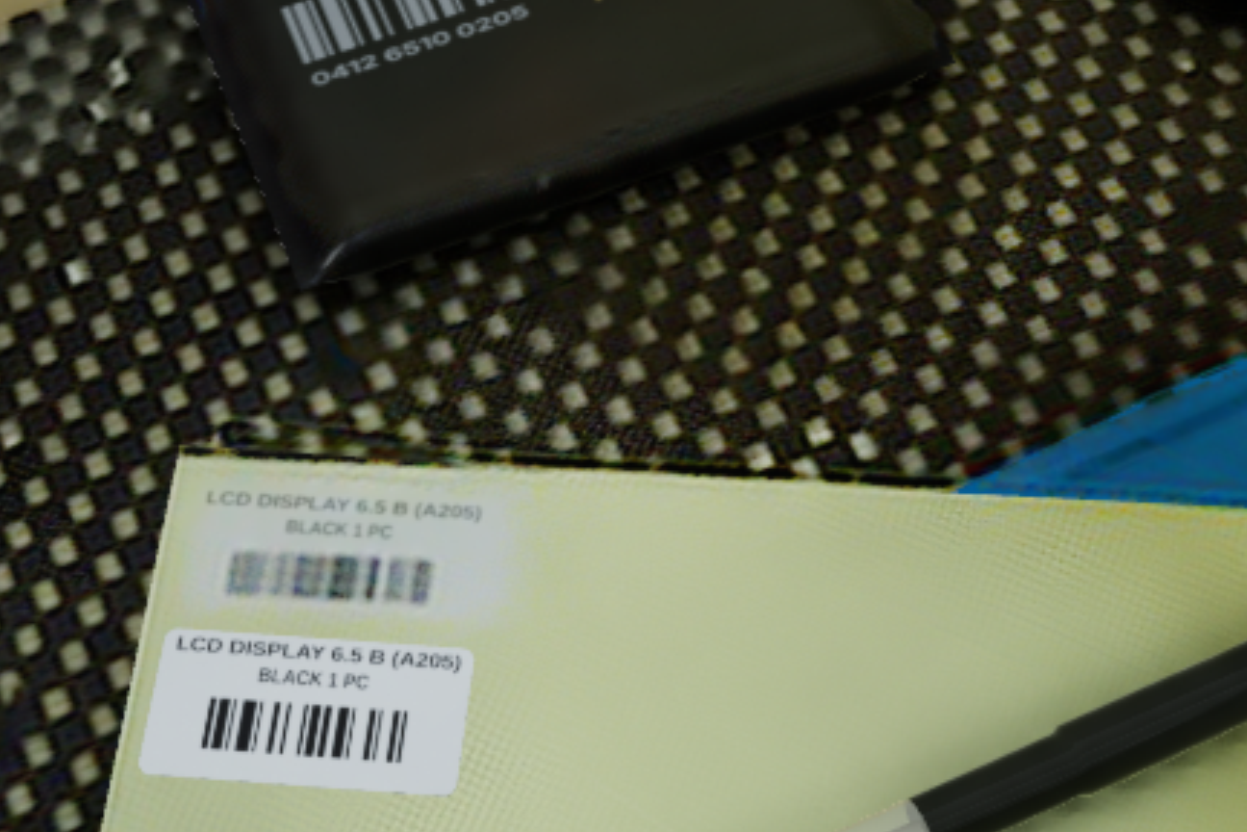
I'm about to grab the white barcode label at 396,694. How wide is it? 1.8 cm.
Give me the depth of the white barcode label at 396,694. 23.7 cm.
